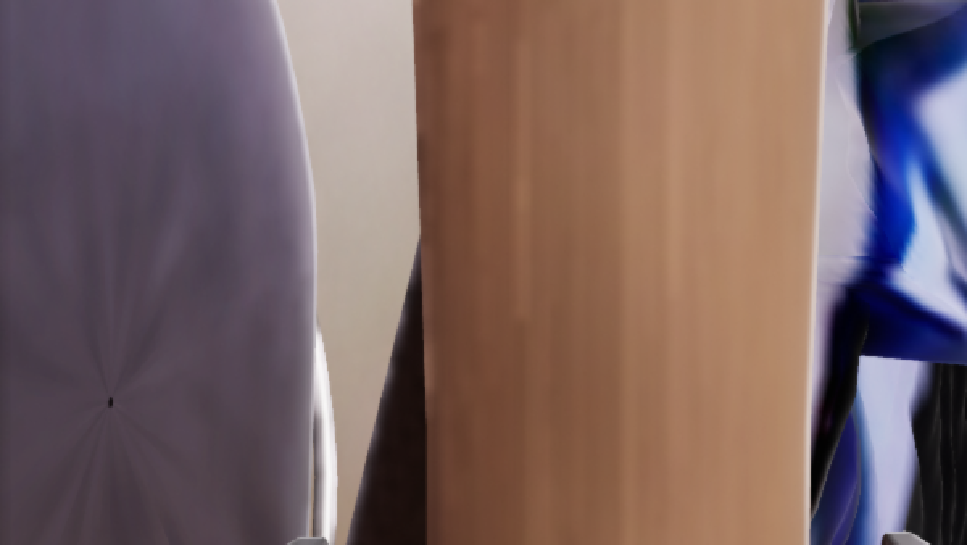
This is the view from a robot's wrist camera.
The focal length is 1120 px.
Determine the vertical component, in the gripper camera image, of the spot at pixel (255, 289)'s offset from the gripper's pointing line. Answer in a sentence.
Jog 11 millimetres up.
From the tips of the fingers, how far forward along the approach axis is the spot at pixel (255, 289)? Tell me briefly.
Around 43 millimetres forward.
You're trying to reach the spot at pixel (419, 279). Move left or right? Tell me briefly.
Left.
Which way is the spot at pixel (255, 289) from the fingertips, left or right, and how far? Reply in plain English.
45 millimetres to the left to line up with the spot at pixel (255, 289).
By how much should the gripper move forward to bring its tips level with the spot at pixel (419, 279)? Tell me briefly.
Something like 30 millimetres.
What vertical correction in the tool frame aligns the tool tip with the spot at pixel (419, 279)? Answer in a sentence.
The spot at pixel (419, 279) is 18 millimetres up.
